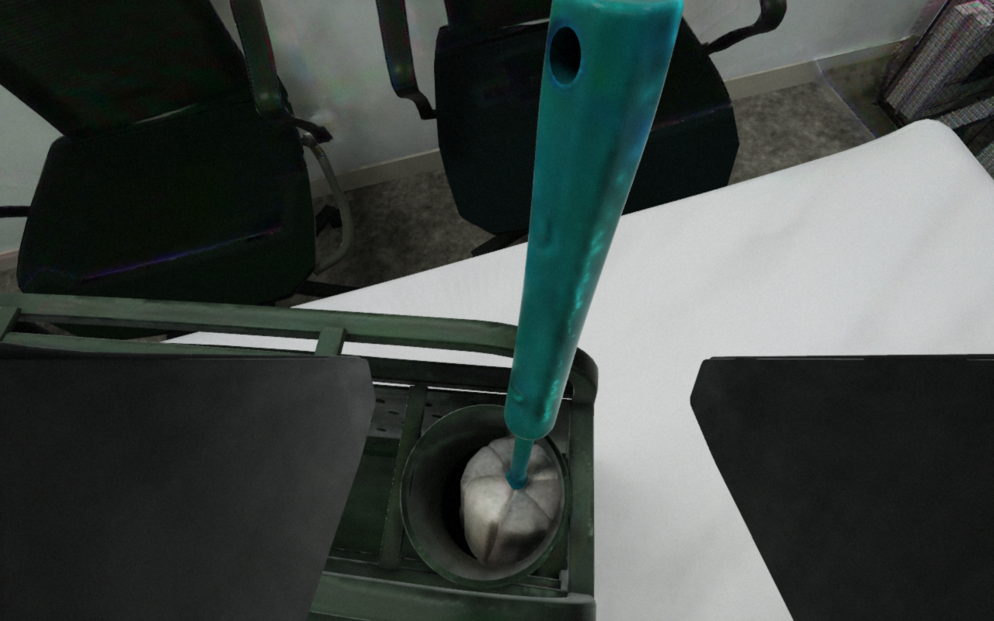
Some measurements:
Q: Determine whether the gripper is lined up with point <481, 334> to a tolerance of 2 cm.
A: no
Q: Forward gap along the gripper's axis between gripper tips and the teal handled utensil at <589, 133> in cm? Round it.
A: 3 cm from the fingertips.
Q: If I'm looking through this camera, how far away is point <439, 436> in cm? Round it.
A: The depth is 24 cm.
